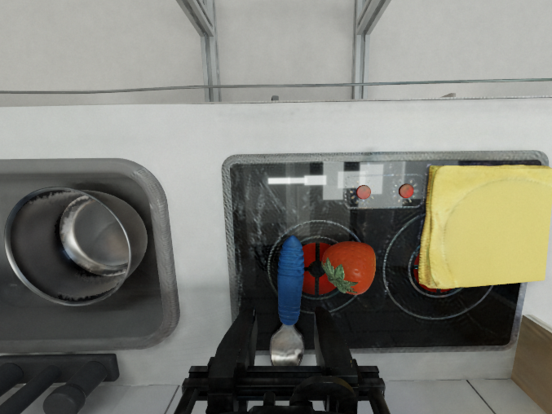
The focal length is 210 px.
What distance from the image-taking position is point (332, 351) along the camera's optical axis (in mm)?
109

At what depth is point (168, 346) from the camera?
217 mm

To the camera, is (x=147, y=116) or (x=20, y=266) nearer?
(x=147, y=116)

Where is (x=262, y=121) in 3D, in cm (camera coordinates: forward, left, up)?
(16.9, 1.0, 7.2)

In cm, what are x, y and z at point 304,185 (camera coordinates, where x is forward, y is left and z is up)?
(17.3, -2.5, 1.9)

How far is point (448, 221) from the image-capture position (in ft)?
0.542

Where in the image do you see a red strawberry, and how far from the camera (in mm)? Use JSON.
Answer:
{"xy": [357, 274], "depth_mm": 142}

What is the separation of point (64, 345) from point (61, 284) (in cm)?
6.0

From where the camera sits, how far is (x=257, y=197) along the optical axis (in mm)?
178

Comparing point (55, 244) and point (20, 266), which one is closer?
point (20, 266)

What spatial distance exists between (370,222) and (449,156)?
84 millimetres

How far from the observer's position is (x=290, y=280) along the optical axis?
174 mm

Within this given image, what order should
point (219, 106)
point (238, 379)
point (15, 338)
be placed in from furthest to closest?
1. point (15, 338)
2. point (219, 106)
3. point (238, 379)

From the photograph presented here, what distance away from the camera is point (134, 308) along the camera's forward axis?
25.0cm

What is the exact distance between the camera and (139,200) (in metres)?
0.246

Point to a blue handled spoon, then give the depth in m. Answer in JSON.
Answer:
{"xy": [289, 300], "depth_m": 0.177}

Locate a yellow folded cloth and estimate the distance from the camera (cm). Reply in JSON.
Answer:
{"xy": [482, 236], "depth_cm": 16.6}

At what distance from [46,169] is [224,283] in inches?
6.82

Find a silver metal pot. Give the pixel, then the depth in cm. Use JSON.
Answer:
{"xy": [41, 246], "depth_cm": 23.7}

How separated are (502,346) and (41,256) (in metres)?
0.475

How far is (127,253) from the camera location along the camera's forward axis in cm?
25.8
